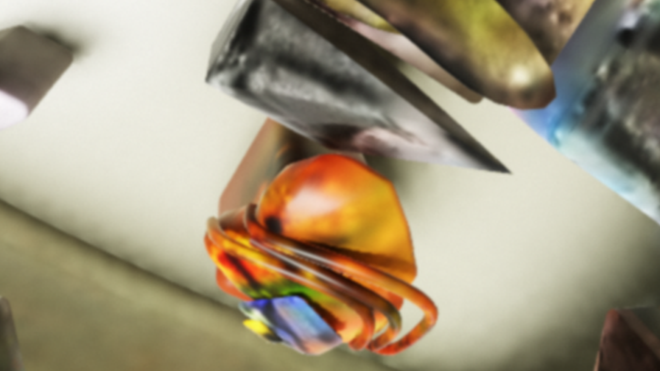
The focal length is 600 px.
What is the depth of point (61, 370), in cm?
24.1
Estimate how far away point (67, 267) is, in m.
0.305
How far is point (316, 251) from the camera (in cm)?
20.5
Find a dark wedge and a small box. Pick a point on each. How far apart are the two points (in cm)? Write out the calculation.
Dark wedge: pixel (276, 66), depth ~ 22.3 cm
Small box: pixel (22, 70), depth ~ 24.0 cm
Difference in the image plane ~ 11.6 cm
Depth difference = 24.0 - 22.3 = 1.7 cm
Total distance = sqrt(difference in the image plane**2 + depth difference**2) = sqrt(11.6**2 + 1.7**2) = 11.7 cm
